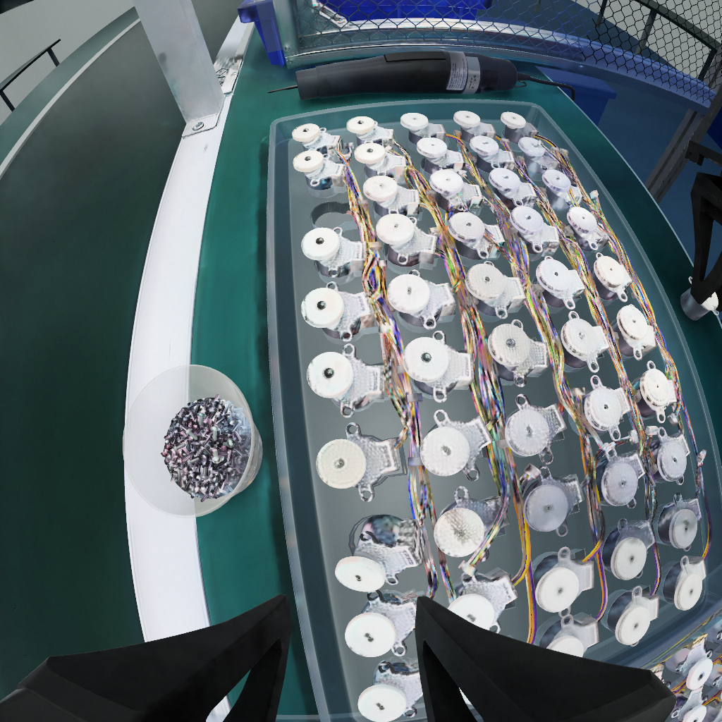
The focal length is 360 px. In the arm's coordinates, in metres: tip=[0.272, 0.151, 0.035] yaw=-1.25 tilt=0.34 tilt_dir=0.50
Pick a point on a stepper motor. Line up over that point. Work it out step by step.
Stepper motor: at (375, 634)
Going straight down, the gripper lands at: (362, 578)
Error right in the picture ≈ 0.005 m
Error up in the picture ≈ -0.026 m
Picture right, in the arm's axes = (cos(yaw), sin(yaw)) = (cos(-1.25), sin(-1.25)) = (0.315, -0.949)
Picture up, in the arm's axes = (-sin(yaw), cos(yaw)) = (0.949, 0.315)
Move = error right × picture right + error up × picture up = 0.005 × (0.315, -0.949) + (-0.026) × (0.949, 0.315) = (-0.023, -0.013) m
Goal = tip + move = (0.272, 0.151) + (-0.023, -0.013) = (0.249, 0.138) m
Length of the move = √((-0.023)² + (-0.013)²) = 0.026 m
Lined up before the move (within 0.02 m)? 0.026 ≥ 0.02, so no
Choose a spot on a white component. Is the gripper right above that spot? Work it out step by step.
White component: at (433, 300)
Going straight down, the gripper lands at: (362, 578)
Error right in the picture ≈ 0.038 m
Error up in the picture ≈ 0.136 m
Picture right, in the arm's axes = (cos(yaw), sin(yaw)) = (cos(-1.25), sin(-1.25)) = (0.315, -0.949)
Picture up, in the arm's axes = (-sin(yaw), cos(yaw)) = (0.949, 0.315)
Move = error right × picture right + error up × picture up = 0.038 × (0.315, -0.949) + 0.136 × (0.949, 0.315) = (0.141, 0.007) m
Goal = tip + move = (0.272, 0.151) + (0.141, 0.007) = (0.413, 0.158) m
Length of the move = √(0.141² + 0.007²) = 0.141 m
Lined up (within 0.02 m)? 0.141 ≥ 0.02, so no
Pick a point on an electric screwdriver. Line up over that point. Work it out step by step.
Electric screwdriver: at (349, 77)
Going straight down, the gripper lands at: (362, 578)
Error right in the picture ≈ -0.011 m
Error up in the picture ≈ 0.392 m
Picture right, in the arm's axes = (cos(yaw), sin(yaw)) = (cos(-1.25), sin(-1.25)) = (0.315, -0.949)
Picture up, in the arm's axes = (-sin(yaw), cos(yaw)) = (0.949, 0.315)
Move = error right × picture right + error up × picture up = -0.011 × (0.315, -0.949) + 0.392 × (0.949, 0.315) = (0.369, 0.134) m
Goal = tip + move = (0.272, 0.151) + (0.369, 0.134) = (0.641, 0.285) m
Length of the move = √(0.369² + 0.134²) = 0.393 m
Lined up before the move (within 0.02 m)? 0.393 ≥ 0.02, so no
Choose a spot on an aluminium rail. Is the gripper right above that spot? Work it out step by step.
Aluminium rail: at (176, 214)
Going straight down, the gripper lands at: (362, 578)
Error right in the picture ≈ -0.158 m
Error up in the picture ≈ 0.247 m
Picture right, in the arm's axes = (cos(yaw), sin(yaw)) = (cos(-1.25), sin(-1.25)) = (0.315, -0.949)
Picture up, in the arm's axes = (-sin(yaw), cos(yaw)) = (0.949, 0.315)
Move = error right × picture right + error up × picture up = -0.158 × (0.315, -0.949) + 0.247 × (0.949, 0.315) = (0.185, 0.228) m
Goal = tip + move = (0.272, 0.151) + (0.185, 0.228) = (0.457, 0.379) m
Length of the move = √(0.185² + 0.228²) = 0.294 m
Lined up (within 0.02 m)? 0.294 ≥ 0.02, so no
